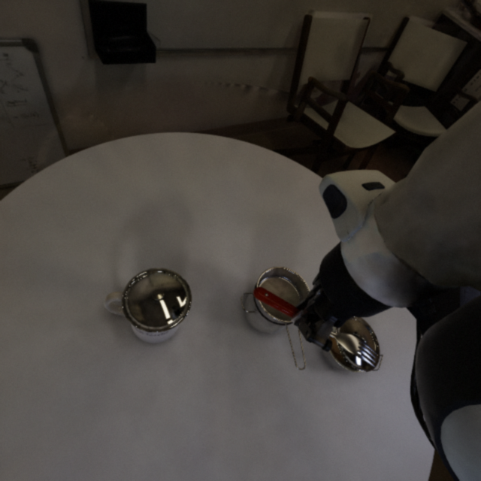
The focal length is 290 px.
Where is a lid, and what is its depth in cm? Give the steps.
Position in the image: (143, 300)
Opposite edges: (125, 315), (187, 284)
Size in pixels = √((187 − 125)² + (315 − 284)²) = 69 px
Actual size ≈ 9.6 cm
Depth = focal length × actual size / size in pixels = 290 × 9.6 / 69 = 40.3 cm
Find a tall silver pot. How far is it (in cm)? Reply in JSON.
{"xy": [259, 325], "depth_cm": 51.9}
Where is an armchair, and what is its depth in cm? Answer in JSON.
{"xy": [402, 119], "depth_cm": 188.9}
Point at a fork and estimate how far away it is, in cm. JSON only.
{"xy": [352, 347], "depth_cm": 39.5}
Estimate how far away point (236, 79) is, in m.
1.589
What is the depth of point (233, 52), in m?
1.429
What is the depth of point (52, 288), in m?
0.489
